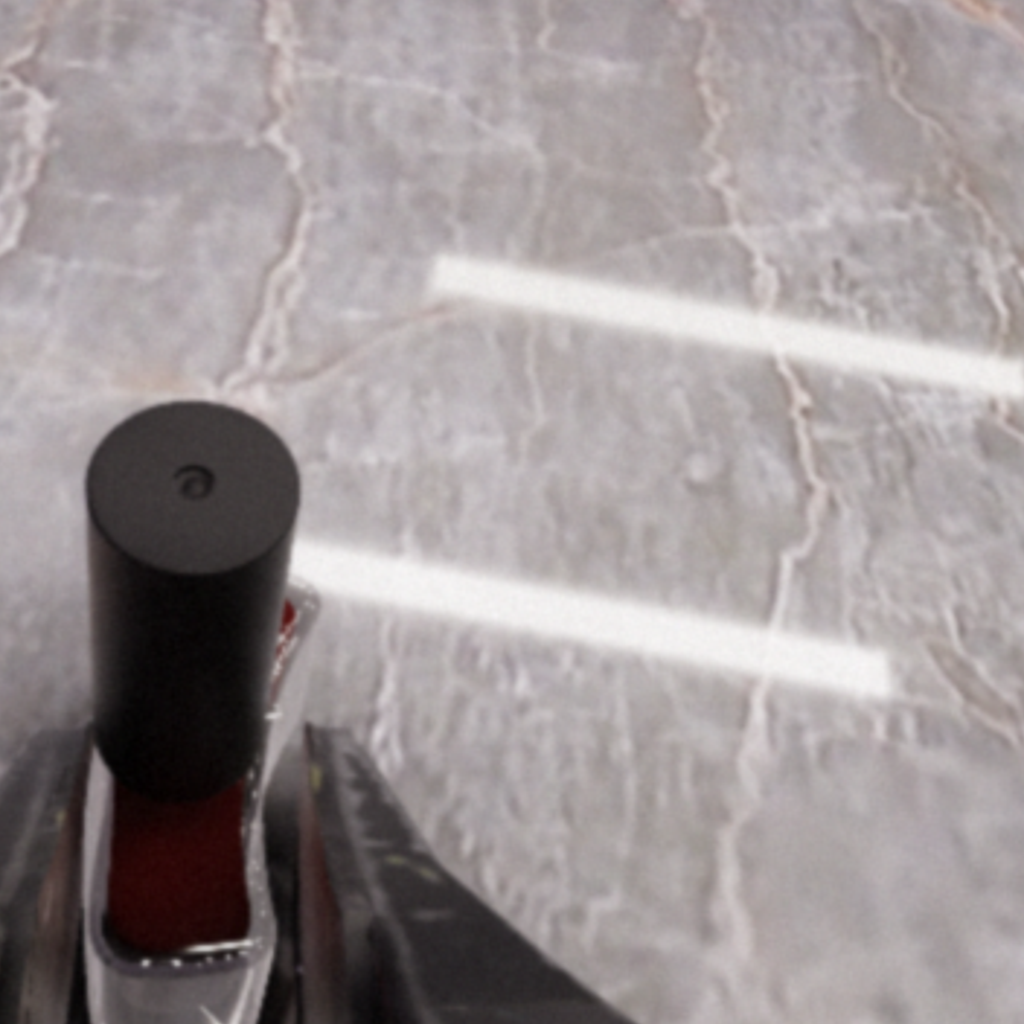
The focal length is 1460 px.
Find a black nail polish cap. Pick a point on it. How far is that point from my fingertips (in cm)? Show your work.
Where the fingertips would meet: pixel (192, 720), depth ≈ 13.9 cm
Black nail polish cap: pixel (184, 469), depth ≈ 10.3 cm
Forward = object depth − fingertip depth = 10.3 − 13.9 = -3.6 cm
Right of the fingertips ≈ 0.3 cm
Down from the fingertips ≈ -2.7 cm
Straight-line distance = √(forward² + right² + down²) = √((-3.6)² + 0.3² + (-2.7)²) = 4.5 cm
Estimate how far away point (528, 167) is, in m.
0.22
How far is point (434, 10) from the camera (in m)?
0.24
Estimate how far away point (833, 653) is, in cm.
17.1
